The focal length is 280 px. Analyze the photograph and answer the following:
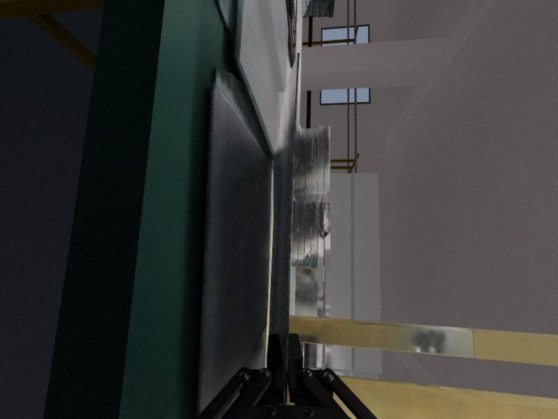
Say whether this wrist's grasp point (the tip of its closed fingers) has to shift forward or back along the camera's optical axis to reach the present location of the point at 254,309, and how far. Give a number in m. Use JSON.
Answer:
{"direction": "forward", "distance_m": 0.129}

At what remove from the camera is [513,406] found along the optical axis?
0.382 m

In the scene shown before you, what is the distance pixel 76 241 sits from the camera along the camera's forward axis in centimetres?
10.6

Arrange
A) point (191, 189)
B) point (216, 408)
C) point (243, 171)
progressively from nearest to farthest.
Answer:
point (216, 408), point (191, 189), point (243, 171)

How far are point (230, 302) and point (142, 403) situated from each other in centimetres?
10.3

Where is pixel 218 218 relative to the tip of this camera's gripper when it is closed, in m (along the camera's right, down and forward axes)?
(-0.041, -0.074, 0.007)

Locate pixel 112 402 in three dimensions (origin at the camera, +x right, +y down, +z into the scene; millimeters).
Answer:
(-57, 66, 95)

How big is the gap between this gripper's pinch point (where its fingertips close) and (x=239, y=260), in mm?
81

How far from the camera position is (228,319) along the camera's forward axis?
205 millimetres

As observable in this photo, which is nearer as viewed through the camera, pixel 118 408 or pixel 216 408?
pixel 118 408

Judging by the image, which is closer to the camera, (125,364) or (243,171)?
(125,364)

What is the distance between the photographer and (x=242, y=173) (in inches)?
9.35

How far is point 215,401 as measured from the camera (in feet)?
0.399

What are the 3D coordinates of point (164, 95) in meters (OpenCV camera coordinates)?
(-0.049, -0.049, 0.119)

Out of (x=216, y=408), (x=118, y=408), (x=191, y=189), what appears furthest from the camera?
(x=191, y=189)

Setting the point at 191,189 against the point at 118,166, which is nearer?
the point at 118,166

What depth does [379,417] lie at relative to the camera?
395mm

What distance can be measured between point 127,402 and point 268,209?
0.986 feet

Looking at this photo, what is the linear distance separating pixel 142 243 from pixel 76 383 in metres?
0.053

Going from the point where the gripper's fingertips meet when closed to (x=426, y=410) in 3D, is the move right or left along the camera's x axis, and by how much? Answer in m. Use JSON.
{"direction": "right", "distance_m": 0.195}

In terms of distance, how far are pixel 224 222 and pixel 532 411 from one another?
0.478 m

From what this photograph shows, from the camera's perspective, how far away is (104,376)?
0.316ft

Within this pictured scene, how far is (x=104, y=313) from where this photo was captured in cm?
10.0

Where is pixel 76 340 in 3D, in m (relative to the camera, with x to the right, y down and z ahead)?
(-0.074, 0.047, 0.100)

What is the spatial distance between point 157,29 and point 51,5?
2.476ft

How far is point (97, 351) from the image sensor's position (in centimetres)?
9.8
